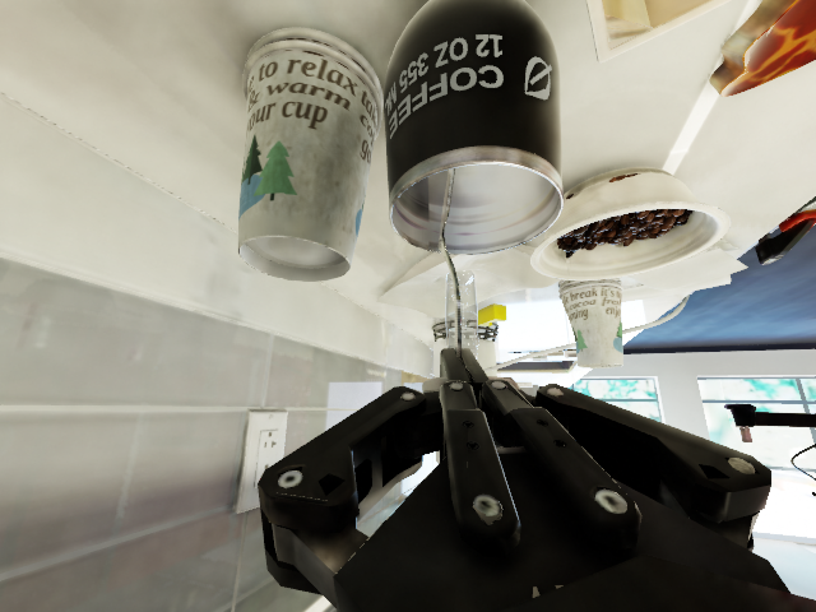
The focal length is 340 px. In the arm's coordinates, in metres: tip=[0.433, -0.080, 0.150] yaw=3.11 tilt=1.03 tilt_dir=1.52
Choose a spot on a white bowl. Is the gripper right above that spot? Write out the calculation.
White bowl: at (668, 191)
Going straight down, the gripper lands at: (448, 104)
Error right in the image ≈ 0.179 m
Error up in the image ≈ -0.045 m
Image right, in the arm's axes = (cos(yaw), sin(yaw)) = (cos(3.11), sin(3.11)) = (-1.000, 0.032)
Image up, in the arm's axes = (-sin(yaw), cos(yaw)) = (-0.032, -1.000)
Move = error right * image right + error up * image up = 0.179 * (-1.000, 0.032) + (-0.045) * (-0.032, -1.000) = (-0.178, 0.051) m
Target = tip + move = (0.433, -0.080) + (-0.178, 0.051) = (0.255, -0.029) m
Distance to move = sqrt((-0.178)^2 + 0.051^2) = 0.185 m
Lined up (within 0.02 m)? 0.185 >= 0.02, so no
